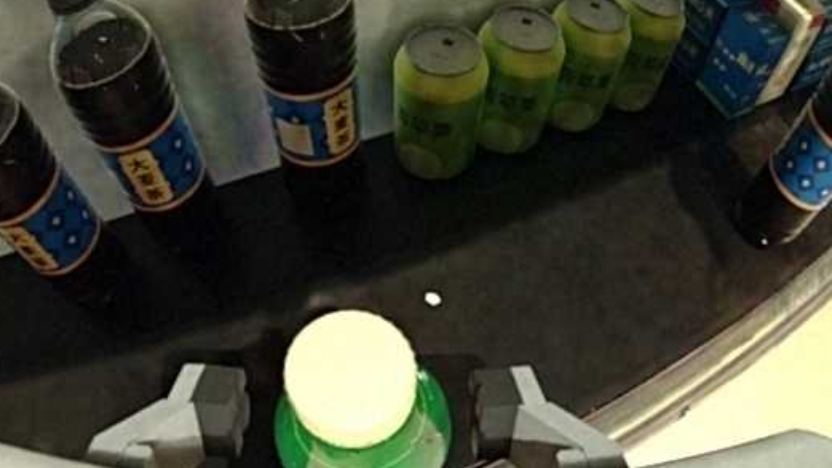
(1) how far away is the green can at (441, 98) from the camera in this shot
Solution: 354 mm
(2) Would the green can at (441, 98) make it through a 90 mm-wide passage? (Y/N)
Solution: Y
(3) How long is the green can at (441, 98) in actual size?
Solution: 120 mm
